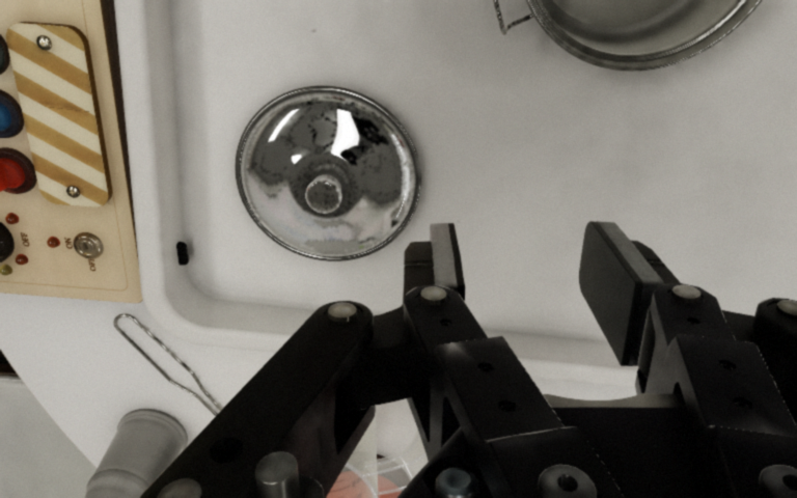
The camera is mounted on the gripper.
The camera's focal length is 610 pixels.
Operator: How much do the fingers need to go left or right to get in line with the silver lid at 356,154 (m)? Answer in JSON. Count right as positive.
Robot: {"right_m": -0.052}
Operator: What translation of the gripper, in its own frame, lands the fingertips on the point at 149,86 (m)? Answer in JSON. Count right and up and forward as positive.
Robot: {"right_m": -0.140, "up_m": 0.023, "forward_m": 0.116}
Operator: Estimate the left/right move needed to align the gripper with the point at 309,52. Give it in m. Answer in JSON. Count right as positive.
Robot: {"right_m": -0.073}
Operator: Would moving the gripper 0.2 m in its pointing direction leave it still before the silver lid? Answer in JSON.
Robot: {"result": false}
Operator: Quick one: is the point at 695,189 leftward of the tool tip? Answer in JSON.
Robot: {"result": false}
